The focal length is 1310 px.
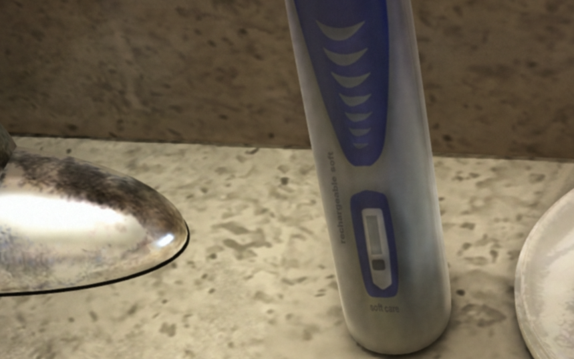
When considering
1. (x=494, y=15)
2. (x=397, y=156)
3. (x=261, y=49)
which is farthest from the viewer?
(x=261, y=49)

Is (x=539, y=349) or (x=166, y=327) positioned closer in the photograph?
(x=539, y=349)

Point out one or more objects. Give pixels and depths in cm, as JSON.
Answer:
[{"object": "electric toothbrush", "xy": [342, 21], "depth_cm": 26.1}]

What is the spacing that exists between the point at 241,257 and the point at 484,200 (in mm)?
70

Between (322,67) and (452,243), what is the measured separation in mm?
103

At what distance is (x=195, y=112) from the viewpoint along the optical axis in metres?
0.393

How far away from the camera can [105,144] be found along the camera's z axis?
1.346 ft

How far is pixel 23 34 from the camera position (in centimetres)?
38.7

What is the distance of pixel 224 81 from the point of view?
15.01 inches

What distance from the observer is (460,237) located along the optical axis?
359mm

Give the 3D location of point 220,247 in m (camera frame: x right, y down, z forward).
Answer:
(-0.019, 0.019, 0.371)

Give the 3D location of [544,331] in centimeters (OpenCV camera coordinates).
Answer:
(6.3, 3.7, 32.2)

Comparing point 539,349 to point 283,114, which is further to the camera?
point 283,114

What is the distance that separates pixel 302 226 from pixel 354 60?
0.111m

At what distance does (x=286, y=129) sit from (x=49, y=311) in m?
0.087

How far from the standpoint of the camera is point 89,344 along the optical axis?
1.160 feet

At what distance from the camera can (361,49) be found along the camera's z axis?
26.5cm

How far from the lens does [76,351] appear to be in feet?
1.157
